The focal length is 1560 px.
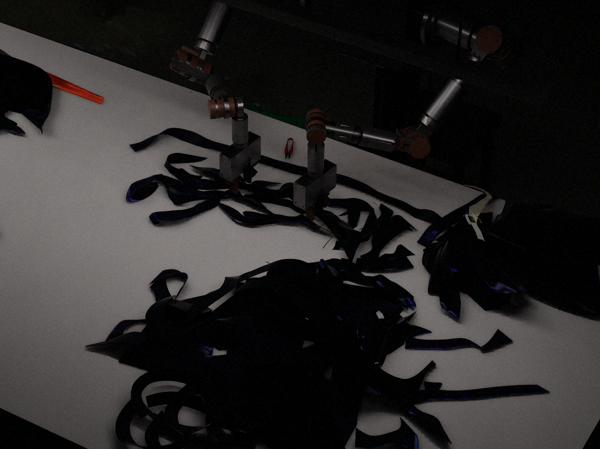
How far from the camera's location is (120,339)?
13.670 feet

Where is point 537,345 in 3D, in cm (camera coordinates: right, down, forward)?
(64.4, 32.9, 421.6)

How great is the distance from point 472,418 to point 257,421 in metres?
0.555

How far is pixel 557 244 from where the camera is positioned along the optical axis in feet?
14.693

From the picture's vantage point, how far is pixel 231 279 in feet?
14.160

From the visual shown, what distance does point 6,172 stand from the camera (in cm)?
476.1

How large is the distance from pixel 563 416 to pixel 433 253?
67.1cm

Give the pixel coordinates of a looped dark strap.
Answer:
(159, 282)

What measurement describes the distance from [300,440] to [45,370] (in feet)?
2.390

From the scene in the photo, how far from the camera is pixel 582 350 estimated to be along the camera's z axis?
13.799 ft

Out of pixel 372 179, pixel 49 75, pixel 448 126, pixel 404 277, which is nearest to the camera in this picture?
pixel 404 277

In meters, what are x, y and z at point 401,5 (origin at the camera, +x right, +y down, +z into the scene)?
(0.297, -0.644, 4.568)

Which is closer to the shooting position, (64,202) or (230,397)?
(230,397)

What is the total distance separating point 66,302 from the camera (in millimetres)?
4315

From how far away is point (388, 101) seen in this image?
5188mm

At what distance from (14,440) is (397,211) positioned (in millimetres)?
1427

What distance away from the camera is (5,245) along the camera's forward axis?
449.8 cm

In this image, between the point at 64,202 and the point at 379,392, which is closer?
the point at 379,392
